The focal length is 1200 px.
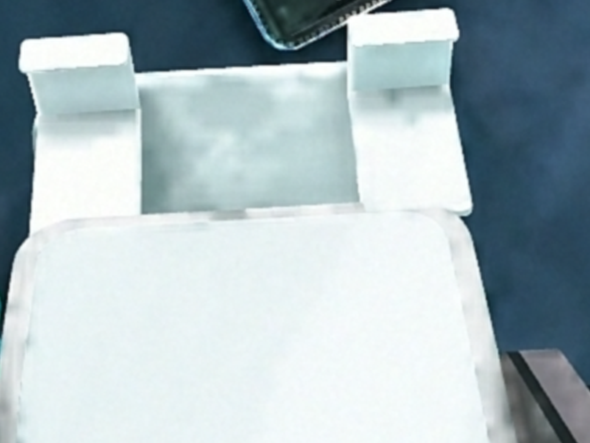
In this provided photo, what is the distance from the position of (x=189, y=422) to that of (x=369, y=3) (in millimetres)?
159

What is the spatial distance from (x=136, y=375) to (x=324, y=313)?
2.6cm

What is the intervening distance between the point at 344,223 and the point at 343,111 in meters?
0.031

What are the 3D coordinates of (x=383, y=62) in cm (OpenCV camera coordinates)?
(1.3, -2.4, 18.3)

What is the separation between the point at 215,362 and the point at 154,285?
0.015 meters

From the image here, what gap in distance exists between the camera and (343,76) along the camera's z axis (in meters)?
0.191

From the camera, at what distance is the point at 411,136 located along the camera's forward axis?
7.06 inches

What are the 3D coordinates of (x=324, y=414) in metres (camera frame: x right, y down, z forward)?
(0.004, 0.024, 0.147)

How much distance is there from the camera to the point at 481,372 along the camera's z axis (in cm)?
15.1

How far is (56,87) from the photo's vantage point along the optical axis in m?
0.182

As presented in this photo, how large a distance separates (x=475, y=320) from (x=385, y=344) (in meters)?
0.013

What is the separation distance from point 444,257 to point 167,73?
0.058 metres

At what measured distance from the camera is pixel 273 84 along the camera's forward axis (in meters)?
0.191

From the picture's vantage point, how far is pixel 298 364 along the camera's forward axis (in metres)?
0.152

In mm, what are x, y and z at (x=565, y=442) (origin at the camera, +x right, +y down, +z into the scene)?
(28, 23, 124)

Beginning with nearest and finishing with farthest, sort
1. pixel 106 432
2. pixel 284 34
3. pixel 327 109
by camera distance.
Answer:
1. pixel 106 432
2. pixel 327 109
3. pixel 284 34

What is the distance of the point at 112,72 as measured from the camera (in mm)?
180

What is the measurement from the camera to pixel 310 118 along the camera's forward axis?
193 millimetres

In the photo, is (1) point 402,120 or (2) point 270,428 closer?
(2) point 270,428

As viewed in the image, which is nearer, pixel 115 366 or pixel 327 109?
pixel 115 366

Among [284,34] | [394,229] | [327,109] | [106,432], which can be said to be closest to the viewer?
[106,432]

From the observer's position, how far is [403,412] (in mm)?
147

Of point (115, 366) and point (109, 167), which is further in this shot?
point (109, 167)
